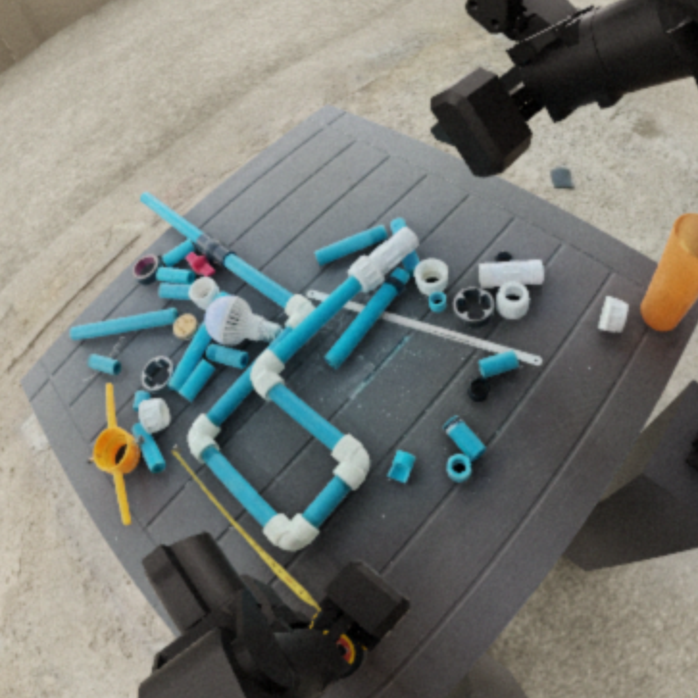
- In this picture, how far from the camera is the blue pipe assembly near (381, 262)? (in centimetres) A rough figure will do. Digits only.
= 59
- In this picture, how far from the camera is the orange cup near (679, 285)? (in centimetres) A rough figure will do. Digits only.
= 44
- In this picture, how far from the camera is point (520, 660)? (in centimetres) A rough figure will do. Digits only.
= 95
